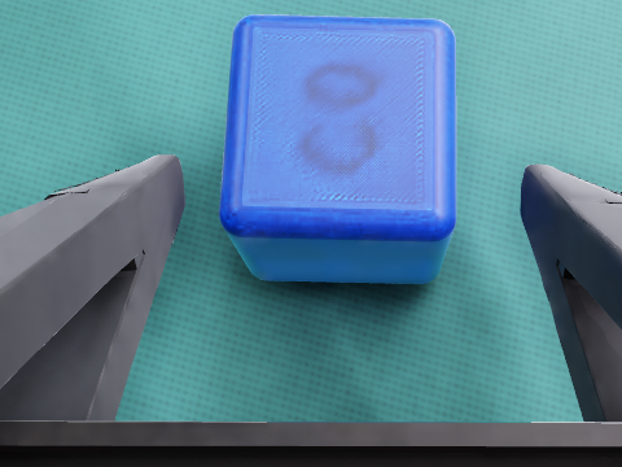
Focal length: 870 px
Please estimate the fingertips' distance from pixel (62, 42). 78 mm
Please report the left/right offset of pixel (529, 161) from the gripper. Right 37 mm
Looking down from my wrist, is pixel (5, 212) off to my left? Yes
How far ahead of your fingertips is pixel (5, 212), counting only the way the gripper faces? 11 mm
